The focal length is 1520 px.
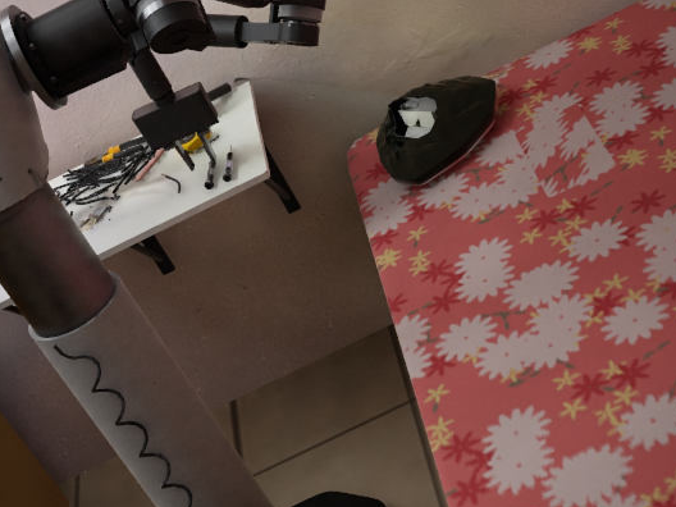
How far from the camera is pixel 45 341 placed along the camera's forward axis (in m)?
2.590

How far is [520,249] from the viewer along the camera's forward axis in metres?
2.722

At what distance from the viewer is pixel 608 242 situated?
2615mm

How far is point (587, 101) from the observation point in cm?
302.6

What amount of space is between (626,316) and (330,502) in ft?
3.282

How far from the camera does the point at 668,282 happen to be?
2453 mm

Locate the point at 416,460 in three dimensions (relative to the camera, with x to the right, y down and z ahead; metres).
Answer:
(0.168, 0.441, 3.239)

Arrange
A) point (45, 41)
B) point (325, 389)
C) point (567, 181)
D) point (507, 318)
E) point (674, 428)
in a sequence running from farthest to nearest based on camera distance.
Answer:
point (325, 389) > point (567, 181) > point (507, 318) > point (45, 41) > point (674, 428)

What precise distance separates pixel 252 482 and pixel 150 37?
0.935 m

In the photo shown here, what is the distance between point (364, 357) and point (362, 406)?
0.591 feet

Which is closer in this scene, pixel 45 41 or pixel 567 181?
pixel 45 41

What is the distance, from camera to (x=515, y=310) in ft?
8.474

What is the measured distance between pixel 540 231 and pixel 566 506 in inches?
27.78

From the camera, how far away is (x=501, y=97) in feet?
10.494

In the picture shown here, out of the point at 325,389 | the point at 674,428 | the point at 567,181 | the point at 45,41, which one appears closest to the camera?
the point at 674,428

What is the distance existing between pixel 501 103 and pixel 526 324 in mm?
778

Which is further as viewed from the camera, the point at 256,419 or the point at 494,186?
the point at 256,419

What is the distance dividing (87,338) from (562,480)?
2.810 ft

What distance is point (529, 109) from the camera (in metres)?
3.106

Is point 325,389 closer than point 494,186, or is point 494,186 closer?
point 494,186

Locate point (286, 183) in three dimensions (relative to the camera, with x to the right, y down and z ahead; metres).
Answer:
(-0.117, -0.158, 3.442)

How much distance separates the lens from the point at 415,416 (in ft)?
11.017

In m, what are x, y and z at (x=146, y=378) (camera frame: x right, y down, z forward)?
(-0.330, 0.216, 2.653)
